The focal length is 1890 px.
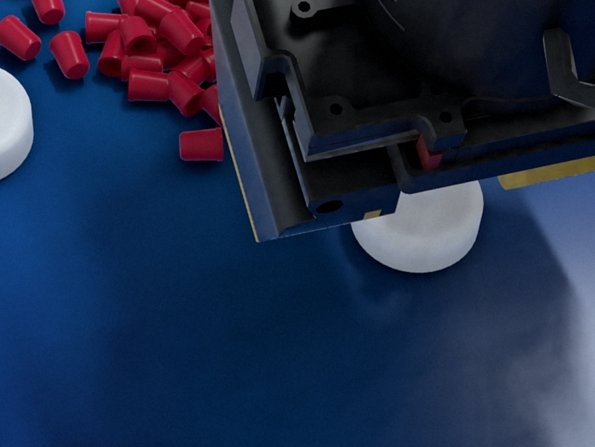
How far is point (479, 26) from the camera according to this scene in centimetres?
34.0

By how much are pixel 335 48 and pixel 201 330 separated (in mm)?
108

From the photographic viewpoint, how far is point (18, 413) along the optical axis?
43.6cm

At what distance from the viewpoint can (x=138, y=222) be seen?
1.537 feet

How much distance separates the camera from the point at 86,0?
50.9cm

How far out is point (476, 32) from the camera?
0.342 m

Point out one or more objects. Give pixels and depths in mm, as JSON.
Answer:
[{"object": "red plug", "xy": [203, 147], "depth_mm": 474}]

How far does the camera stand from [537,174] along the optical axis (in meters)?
0.441

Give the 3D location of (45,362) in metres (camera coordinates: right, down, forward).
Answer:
(-0.059, 0.033, 0.444)

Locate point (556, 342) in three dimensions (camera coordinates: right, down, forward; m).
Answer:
(0.062, 0.029, 0.456)

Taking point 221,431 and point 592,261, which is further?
point 592,261

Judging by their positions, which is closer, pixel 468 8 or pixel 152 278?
pixel 468 8

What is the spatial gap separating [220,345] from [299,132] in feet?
0.326

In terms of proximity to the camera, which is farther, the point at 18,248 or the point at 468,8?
the point at 18,248

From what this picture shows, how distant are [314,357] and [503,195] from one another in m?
0.069

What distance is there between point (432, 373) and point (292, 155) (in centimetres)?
8.8

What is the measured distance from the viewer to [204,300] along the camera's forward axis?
457 mm

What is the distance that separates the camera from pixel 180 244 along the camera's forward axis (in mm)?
465
